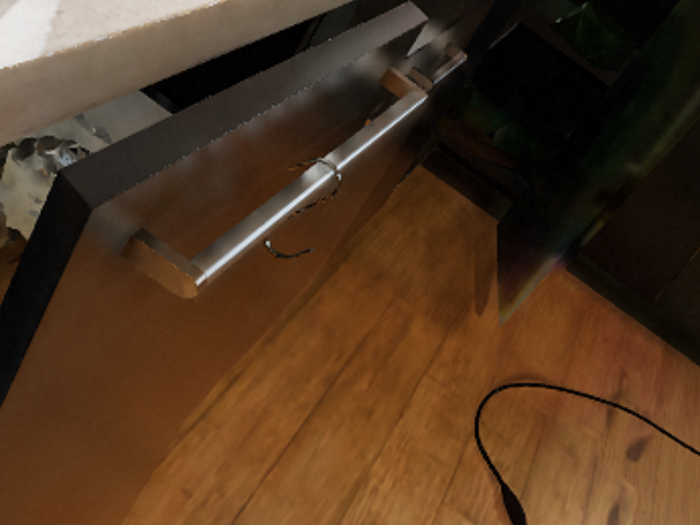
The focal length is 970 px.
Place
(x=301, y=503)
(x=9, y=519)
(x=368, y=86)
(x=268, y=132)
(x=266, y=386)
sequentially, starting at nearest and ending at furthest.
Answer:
(x=268, y=132)
(x=9, y=519)
(x=368, y=86)
(x=301, y=503)
(x=266, y=386)

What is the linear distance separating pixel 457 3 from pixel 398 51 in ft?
1.649

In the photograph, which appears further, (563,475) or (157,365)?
(563,475)

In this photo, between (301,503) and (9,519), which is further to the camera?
(301,503)

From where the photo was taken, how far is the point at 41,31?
325mm

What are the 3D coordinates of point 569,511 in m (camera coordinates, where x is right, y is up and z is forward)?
(0.420, -0.479, 1.824)

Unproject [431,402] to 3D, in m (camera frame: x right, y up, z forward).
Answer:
(0.158, -0.272, 1.871)

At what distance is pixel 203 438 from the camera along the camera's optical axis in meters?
1.516

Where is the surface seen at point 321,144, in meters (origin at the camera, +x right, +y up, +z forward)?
(-0.018, 0.076, 0.634)

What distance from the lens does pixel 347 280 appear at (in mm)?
2049

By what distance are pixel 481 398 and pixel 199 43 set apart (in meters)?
1.618

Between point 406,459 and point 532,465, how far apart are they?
1.025 ft

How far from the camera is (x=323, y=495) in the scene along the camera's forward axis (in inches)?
60.88

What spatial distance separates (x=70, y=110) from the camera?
0.357 metres

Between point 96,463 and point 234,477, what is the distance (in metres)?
0.857

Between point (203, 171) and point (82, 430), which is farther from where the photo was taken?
point (82, 430)

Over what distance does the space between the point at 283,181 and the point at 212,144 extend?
0.185 m

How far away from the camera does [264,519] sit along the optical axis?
1452 mm

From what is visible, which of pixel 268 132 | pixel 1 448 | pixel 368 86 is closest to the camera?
pixel 1 448

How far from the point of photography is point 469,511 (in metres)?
1.685

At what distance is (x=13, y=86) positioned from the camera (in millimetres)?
310

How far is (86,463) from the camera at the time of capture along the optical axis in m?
0.621

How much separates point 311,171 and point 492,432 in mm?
1471
